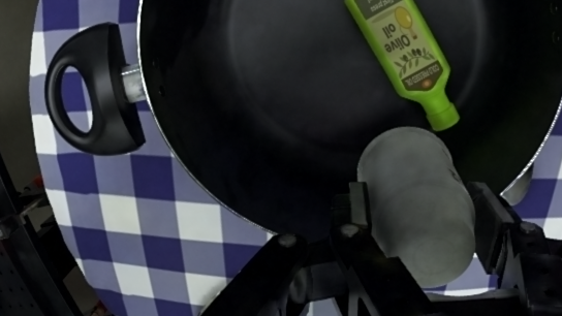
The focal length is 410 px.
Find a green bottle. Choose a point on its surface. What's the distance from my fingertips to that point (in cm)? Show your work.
Where the fingertips would meet: at (414, 200), depth: about 16.9 cm
Green bottle: at (372, 9), depth: about 26.6 cm
Forward = object depth - fingertip depth = 26.6 - 16.9 = 9.7 cm
Right of the fingertips: about -0.7 cm
Down from the fingertips: about -12.1 cm
Distance = sqrt(forward^2 + right^2 + down^2) = sqrt(9.7^2 + (-0.7)^2 + (-12.1)^2) = 15.5 cm
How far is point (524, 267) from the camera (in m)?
0.094
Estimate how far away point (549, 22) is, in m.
0.217
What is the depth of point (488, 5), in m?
0.284
